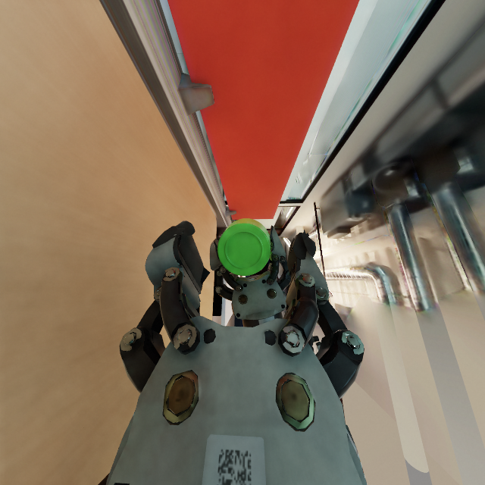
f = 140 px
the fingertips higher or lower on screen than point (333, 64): Lower
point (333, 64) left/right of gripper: Right
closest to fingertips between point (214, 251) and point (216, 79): Point (214, 251)
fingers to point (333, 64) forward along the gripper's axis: 0.37 meters
